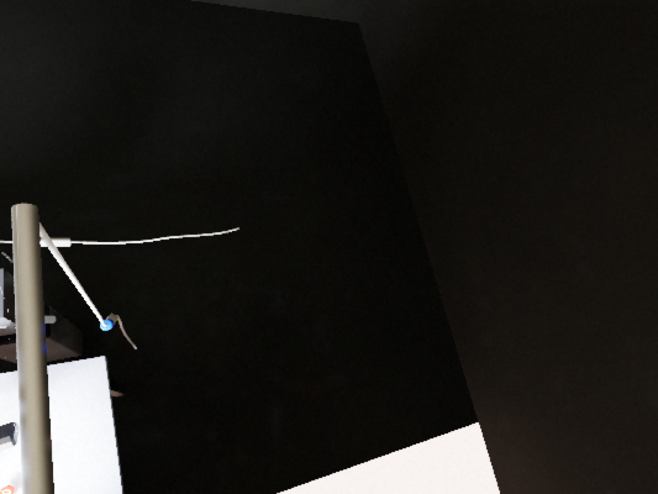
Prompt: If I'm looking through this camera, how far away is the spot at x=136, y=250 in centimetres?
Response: 207

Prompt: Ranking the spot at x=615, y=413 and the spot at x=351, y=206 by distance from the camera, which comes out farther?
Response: spot at x=351, y=206

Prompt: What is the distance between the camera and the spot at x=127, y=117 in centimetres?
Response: 230

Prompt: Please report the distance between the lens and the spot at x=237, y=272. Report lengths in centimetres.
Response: 218

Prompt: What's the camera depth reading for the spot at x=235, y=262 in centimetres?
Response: 220

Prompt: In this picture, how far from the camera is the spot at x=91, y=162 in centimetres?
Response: 215

